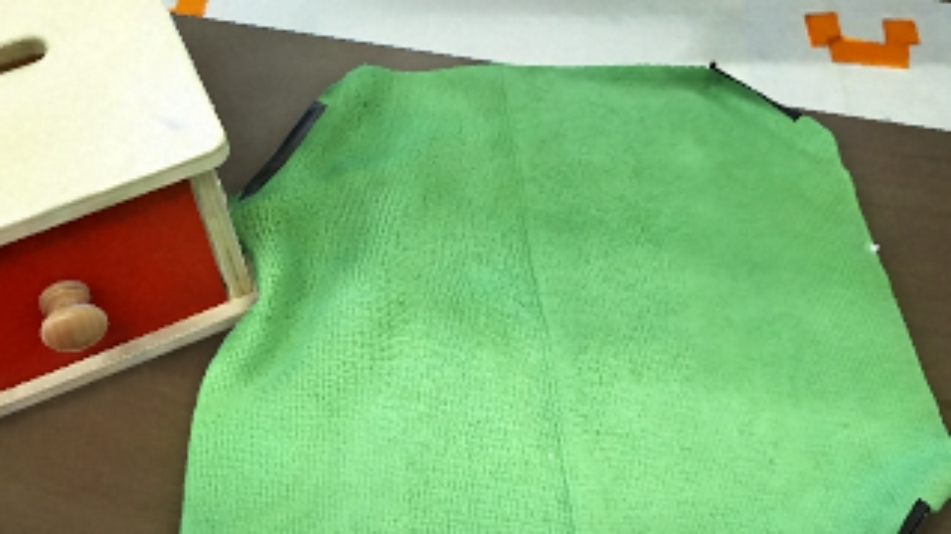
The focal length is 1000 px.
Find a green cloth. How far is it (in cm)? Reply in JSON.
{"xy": [523, 269], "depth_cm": 43.0}
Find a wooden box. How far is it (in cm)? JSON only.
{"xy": [25, 52], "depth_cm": 36.9}
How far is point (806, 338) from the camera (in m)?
0.408
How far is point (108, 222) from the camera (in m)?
0.352
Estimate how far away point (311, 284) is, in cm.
43.0
